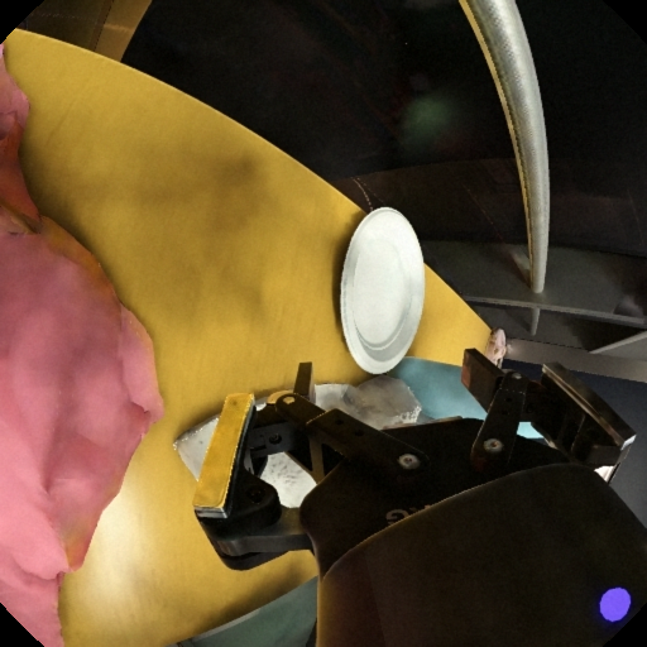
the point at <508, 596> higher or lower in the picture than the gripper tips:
lower
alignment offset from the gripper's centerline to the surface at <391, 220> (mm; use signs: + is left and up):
(-29, 92)
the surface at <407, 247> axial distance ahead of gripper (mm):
182
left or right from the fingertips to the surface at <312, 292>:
left
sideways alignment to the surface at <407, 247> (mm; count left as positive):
-58
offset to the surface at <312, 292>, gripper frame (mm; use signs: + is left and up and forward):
(47, 30, 70)
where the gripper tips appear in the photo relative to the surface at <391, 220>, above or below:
below
